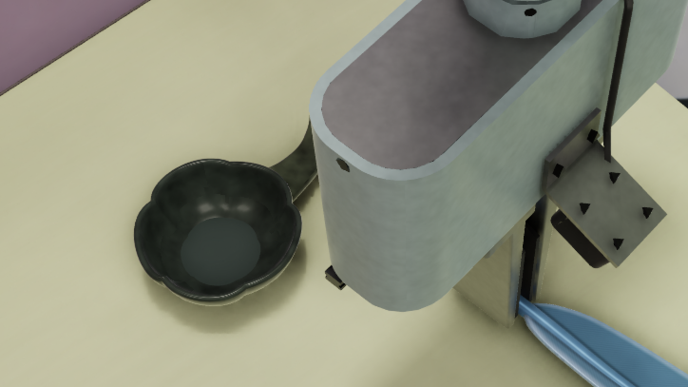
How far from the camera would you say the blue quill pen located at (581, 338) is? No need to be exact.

61 centimetres

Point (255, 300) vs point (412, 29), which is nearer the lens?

point (412, 29)

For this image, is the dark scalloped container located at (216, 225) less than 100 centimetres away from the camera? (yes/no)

yes

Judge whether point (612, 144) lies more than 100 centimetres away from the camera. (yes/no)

no

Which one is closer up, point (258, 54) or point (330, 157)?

point (330, 157)

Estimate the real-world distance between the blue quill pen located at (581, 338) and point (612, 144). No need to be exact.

10 centimetres

